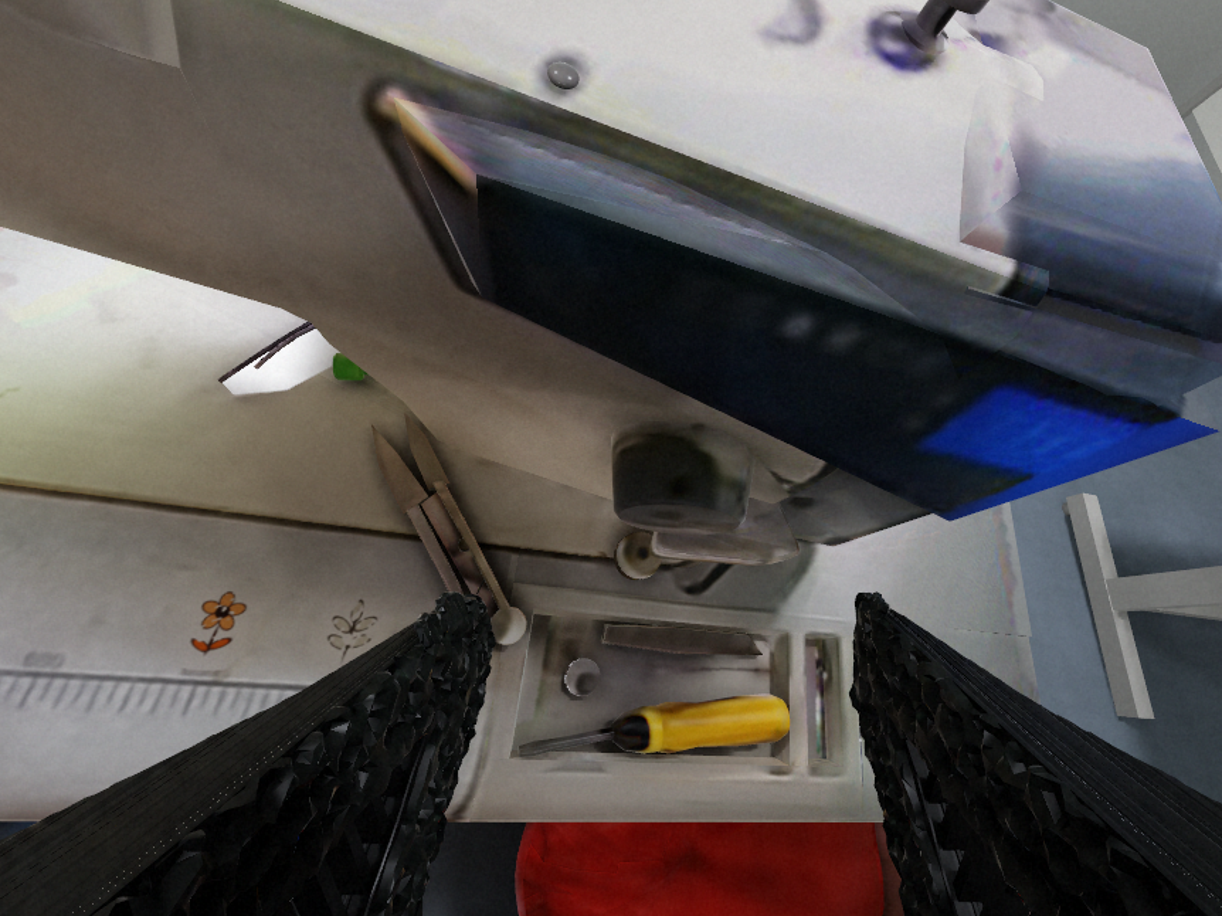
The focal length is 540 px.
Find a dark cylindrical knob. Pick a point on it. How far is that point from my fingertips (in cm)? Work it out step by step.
Where the fingertips would meet: at (668, 626), depth ≈ 9.6 cm
Dark cylindrical knob: at (702, 491), depth ≈ 17.7 cm
Ahead = object depth - fingertip depth = 17.7 - 9.6 = 8.1 cm
Right of the fingertips ≈ 1.0 cm
Down from the fingertips ≈ -1.4 cm
Straight-line distance = √(ahead² + right² + down²) = √(8.1² + 1.0² + (-1.4)²) = 8.3 cm
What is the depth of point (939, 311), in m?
0.129
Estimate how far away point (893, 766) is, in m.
0.077
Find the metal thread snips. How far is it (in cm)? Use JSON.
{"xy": [460, 543], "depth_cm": 25.3}
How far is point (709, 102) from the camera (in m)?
0.107
